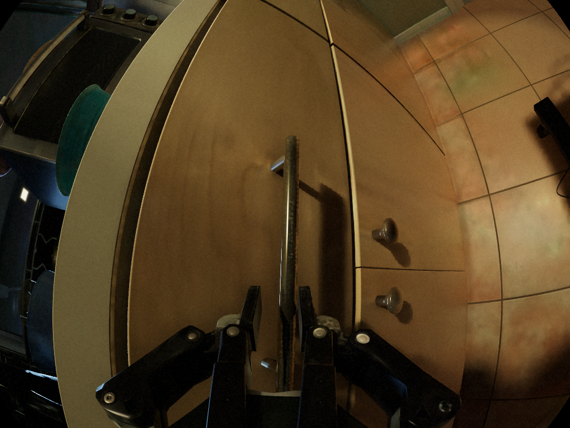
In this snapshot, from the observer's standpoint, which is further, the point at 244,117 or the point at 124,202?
the point at 244,117

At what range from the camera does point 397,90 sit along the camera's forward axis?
20.01 inches

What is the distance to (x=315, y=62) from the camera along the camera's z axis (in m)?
0.291

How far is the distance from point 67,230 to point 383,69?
673 mm

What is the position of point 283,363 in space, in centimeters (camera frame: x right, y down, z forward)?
(-0.1, 9.4, 12.6)

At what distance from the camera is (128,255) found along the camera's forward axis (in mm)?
136

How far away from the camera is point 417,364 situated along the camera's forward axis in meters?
0.270

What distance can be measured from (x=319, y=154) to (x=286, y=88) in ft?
0.279

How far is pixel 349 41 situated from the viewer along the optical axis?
1.353ft

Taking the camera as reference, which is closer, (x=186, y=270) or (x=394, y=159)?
(x=186, y=270)

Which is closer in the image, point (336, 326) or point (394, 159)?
point (336, 326)

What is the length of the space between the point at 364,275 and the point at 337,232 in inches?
2.20

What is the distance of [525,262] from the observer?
0.435 metres

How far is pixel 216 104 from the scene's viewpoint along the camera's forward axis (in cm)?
17.5

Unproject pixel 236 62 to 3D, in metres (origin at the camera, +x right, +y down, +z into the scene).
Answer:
(-0.050, -0.155, 0.200)

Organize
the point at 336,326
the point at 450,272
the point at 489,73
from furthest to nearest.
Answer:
the point at 489,73 > the point at 450,272 > the point at 336,326

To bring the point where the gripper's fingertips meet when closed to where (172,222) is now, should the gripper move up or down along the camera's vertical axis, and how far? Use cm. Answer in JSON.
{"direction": "up", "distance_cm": 4.7}

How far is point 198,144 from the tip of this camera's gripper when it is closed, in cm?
12.1

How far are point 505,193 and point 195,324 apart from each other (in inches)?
35.38

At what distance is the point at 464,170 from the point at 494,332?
1.892 ft

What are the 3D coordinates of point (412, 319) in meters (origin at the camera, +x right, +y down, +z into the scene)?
(0.183, 0.152, 0.277)

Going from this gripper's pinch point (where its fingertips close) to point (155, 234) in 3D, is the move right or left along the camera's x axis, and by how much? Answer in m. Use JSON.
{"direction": "left", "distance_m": 0.076}

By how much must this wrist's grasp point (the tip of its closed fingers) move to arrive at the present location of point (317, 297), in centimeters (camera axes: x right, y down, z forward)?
(3.1, 1.9, 5.0)

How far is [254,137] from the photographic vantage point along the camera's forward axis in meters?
0.191

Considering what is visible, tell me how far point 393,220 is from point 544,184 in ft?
2.412

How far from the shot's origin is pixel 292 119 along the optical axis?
22.6 cm

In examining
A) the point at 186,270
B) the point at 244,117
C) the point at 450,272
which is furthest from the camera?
the point at 450,272
